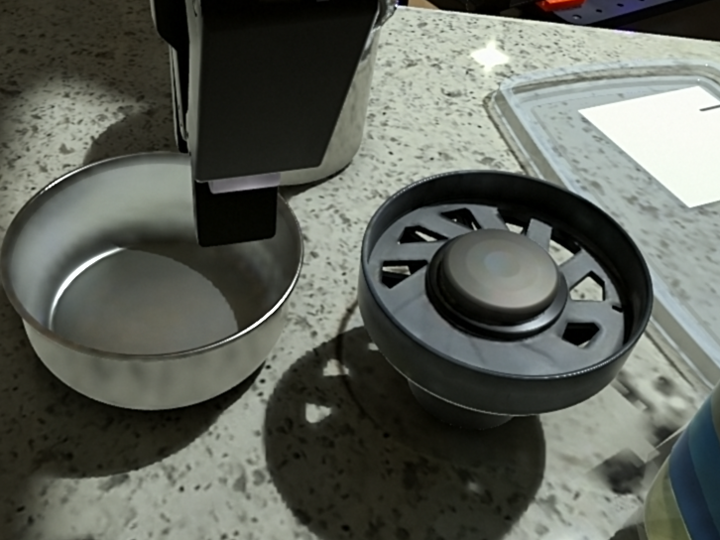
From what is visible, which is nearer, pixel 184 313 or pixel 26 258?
pixel 26 258

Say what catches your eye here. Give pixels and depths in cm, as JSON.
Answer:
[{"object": "silver bowl", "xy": [106, 255], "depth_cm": 34.2}]

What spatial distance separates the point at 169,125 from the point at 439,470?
0.23 meters

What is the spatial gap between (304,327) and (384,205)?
0.224ft

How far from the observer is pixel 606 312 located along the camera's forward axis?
10.97 inches

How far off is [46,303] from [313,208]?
5.16 inches

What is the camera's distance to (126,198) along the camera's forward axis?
13.33 inches

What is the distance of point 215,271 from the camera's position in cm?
34.3

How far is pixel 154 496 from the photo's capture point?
26.8 centimetres

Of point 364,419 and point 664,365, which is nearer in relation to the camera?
point 364,419

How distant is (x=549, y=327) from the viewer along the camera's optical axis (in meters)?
0.27

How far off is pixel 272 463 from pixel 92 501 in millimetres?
62

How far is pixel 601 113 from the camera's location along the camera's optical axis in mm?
461

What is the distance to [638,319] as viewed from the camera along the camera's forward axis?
270 millimetres

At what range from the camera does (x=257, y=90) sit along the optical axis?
136 mm

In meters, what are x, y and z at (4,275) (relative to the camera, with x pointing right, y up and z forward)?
(-0.125, -0.002, 0.272)

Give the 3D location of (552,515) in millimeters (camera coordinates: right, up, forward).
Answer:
(63, -82, 284)

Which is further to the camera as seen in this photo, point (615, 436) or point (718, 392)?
point (615, 436)
